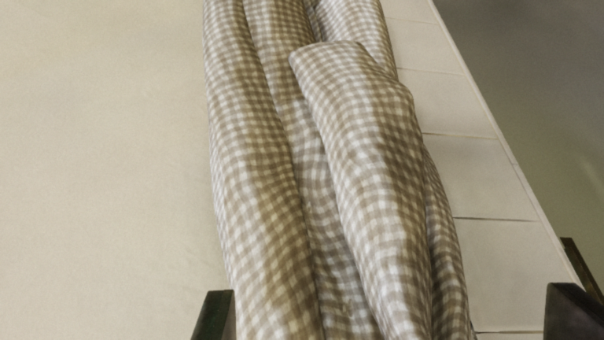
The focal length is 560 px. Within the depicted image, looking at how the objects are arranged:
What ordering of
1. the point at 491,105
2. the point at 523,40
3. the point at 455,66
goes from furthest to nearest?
the point at 523,40 > the point at 491,105 > the point at 455,66

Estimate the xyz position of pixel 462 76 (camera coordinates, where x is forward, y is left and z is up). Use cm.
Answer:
(65.0, -18.6, 10.8)

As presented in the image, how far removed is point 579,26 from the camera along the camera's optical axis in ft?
3.48

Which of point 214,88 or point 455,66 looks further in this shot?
point 455,66

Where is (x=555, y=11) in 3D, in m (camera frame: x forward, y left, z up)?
(1.085, -0.490, 0.306)

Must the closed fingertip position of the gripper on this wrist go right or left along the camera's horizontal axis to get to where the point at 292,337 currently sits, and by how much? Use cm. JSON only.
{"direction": "left", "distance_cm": 2.9}

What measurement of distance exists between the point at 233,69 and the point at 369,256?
0.18 m

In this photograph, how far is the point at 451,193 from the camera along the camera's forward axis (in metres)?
0.51

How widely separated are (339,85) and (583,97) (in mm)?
642

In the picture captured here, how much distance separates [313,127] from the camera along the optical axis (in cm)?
39.7

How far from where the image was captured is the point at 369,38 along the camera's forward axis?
489 mm

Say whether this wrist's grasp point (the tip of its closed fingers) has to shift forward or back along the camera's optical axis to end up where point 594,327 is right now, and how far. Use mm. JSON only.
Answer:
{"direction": "back", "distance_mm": 37}

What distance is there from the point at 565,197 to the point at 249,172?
511 millimetres

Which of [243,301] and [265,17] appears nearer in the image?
[243,301]

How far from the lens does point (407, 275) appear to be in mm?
296

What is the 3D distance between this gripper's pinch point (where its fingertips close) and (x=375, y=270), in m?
0.14

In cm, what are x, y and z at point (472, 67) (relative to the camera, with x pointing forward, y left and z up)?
(87.0, -26.4, 15.9)

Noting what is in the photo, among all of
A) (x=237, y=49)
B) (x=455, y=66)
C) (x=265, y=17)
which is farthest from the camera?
(x=455, y=66)

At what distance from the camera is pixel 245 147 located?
35.3 centimetres

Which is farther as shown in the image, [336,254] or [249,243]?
[336,254]

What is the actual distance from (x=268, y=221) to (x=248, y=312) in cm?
5.5

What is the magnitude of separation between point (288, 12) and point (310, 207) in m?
0.22

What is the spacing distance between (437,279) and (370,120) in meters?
0.11

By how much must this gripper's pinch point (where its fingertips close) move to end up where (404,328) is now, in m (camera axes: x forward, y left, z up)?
(0.109, -0.026, -0.040)

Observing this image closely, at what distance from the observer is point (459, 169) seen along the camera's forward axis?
0.53m

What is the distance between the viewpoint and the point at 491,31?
0.97 metres

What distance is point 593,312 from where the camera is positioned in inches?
5.28
